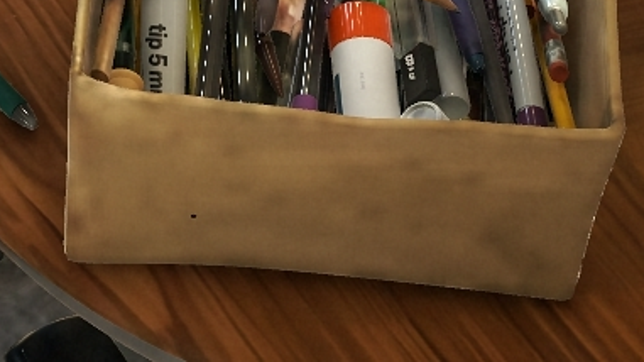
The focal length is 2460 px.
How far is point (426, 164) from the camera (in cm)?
90.1
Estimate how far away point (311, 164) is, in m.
0.903
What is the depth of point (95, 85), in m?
0.887
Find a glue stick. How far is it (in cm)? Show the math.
Position in the image: (347, 38)
Edge pixels: (331, 64), (393, 57)
Size in pixels = √((393 - 331)² + (64 - 57)²) = 62 px
Actual size ≈ 2.5 cm
Distance from the camera = focal length · actual size / size in pixels = 2460 · 2.5 / 62 = 99.2 cm
